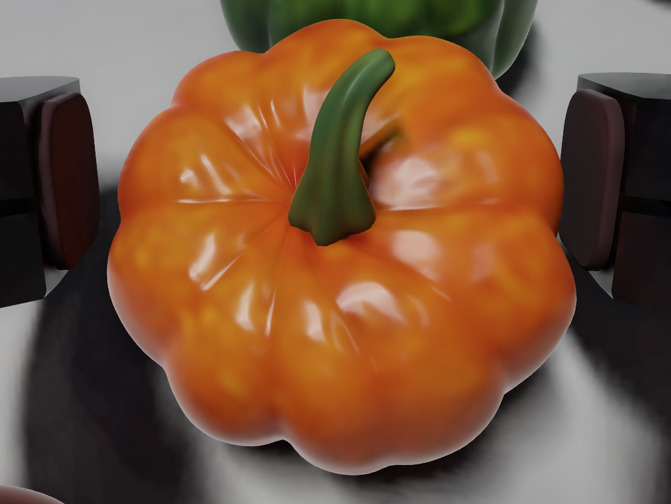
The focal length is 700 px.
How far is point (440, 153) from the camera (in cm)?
10.8
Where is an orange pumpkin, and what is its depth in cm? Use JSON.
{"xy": [347, 181], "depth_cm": 10.0}
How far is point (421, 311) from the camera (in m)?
0.098
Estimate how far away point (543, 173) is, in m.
0.110
